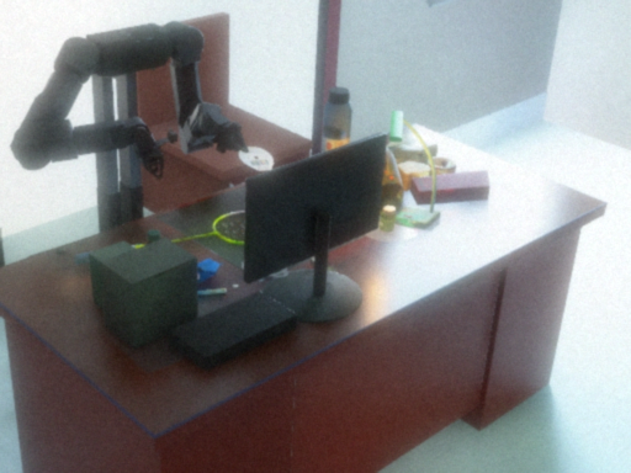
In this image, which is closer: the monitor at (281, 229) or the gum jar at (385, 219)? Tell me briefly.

The monitor sits closer.

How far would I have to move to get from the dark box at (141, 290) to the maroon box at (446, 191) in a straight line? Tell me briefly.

Close to 4.0 ft.

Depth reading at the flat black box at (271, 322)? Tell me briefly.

8.2 ft.

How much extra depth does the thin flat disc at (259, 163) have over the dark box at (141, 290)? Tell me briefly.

It's 2.7 ft farther away.

